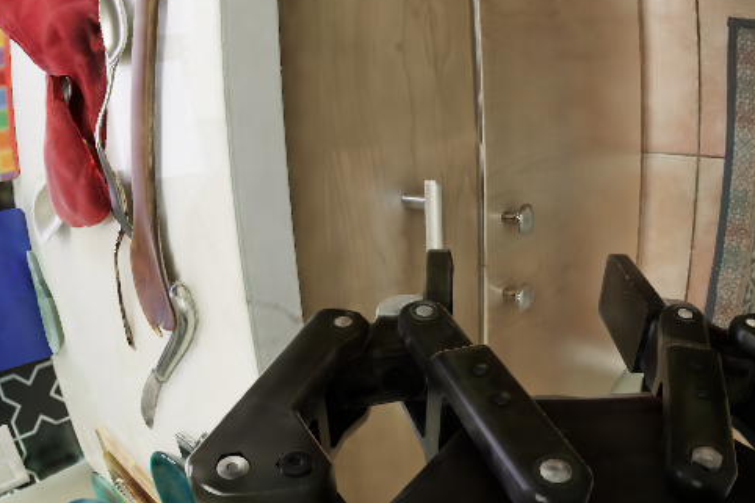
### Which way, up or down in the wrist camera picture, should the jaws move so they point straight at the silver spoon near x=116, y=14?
up

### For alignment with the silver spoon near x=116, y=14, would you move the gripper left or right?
left

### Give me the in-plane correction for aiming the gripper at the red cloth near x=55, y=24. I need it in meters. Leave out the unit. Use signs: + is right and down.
[-0.288, -0.103]

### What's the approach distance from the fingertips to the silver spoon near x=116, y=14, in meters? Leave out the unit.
0.156

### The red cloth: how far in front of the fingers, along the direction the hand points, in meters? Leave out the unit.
0.154

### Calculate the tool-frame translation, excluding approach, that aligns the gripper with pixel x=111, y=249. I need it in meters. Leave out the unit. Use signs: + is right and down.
[-0.282, 0.075]

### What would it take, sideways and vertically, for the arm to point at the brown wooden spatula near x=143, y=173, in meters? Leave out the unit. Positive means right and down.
[-0.198, -0.005]

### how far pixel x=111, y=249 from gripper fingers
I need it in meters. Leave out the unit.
0.343

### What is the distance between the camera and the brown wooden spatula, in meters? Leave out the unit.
0.281

